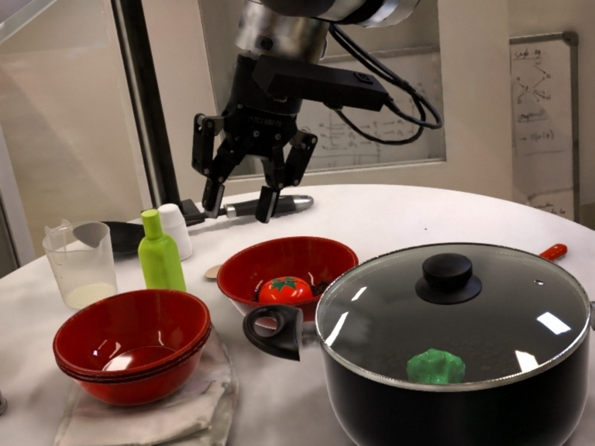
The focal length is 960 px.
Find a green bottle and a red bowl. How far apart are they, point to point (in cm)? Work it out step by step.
Green bottle: pixel (163, 252), depth ≈ 112.6 cm
Red bowl: pixel (126, 346), depth ≈ 105.5 cm
Difference across the image ≈ 10.6 cm
Depth difference = 112.6 − 105.5 = 7.1 cm
Total distance = √(difference across the image² + depth difference²) = √(10.6² + 7.1²) = 12.8 cm
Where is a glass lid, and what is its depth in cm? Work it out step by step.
Location: (448, 297)
Edges: (315, 317), (591, 317)
Span in pixels = 591 − 315 = 276 px
Real span ≈ 24.3 cm
Distance from the camera = focal length × real span / span in pixels = 960 × 24.3 / 276 = 84.5 cm
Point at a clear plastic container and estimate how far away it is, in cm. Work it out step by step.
Location: (73, 263)
Edges: (52, 271), (112, 249)
Span in pixels = √((112 − 52)² + (271 − 249)²) = 64 px
Real span ≈ 7.6 cm
Distance from the camera = focal length × real span / span in pixels = 960 × 7.6 / 64 = 114.0 cm
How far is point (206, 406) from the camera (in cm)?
92.9
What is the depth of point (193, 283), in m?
1.209
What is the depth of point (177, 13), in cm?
236.3
